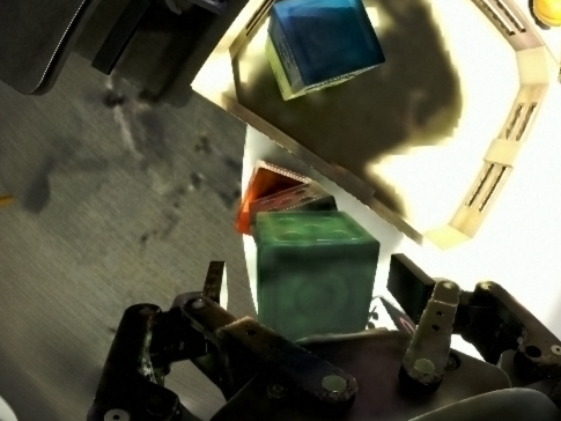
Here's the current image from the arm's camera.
Need the farther of the orange block at [271, 182] and the grey block at [293, 201] from the camera.
orange block
What's the range from the camera to the wooden box tray at [421, 100]? Give it in cm. Roughly is fine. Digits only.
27
Which is the far one, the blue block at [340, 36] or the point at [197, 371]?
point at [197, 371]
need distance the grey block at [293, 201] to the wooden box tray at [421, 100]
Give it in cm. Roughly is fine. Digits only.
18
